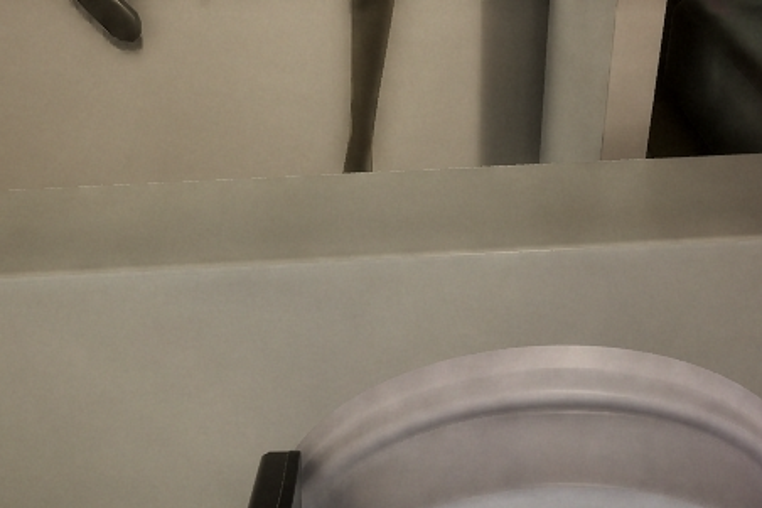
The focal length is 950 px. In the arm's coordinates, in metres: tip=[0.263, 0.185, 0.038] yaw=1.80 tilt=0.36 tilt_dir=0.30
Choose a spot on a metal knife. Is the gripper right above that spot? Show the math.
Metal knife: pixel (363, 105)
Going straight down, the gripper lands at: (497, 301)
Offset right in the picture ≈ -0.027 m
Offset up in the picture ≈ -0.018 m, after correcting for the viewing angle (in raw pixels, the point is above the landing spot)
Picture right, in the arm's axes = (cos(yaw), sin(yaw)) = (cos(1.80), sin(1.80)) = (-0.227, 0.974)
Picture up, in the arm's axes = (-sin(yaw), cos(yaw)) = (-0.974, -0.227)
Move = offset right * picture right + offset up * picture up = -0.027 * (-0.227, 0.974) + (-0.018) * (-0.974, -0.227) = (0.024, -0.022) m
Goal = tip + move = (0.263, 0.185) + (0.024, -0.022) = (0.287, 0.163) m
Length of the move = sqrt(0.024^2 + (-0.022)^2) = 0.033 m
Lined up (within 0.02 m)? 0.033 >= 0.02, so no
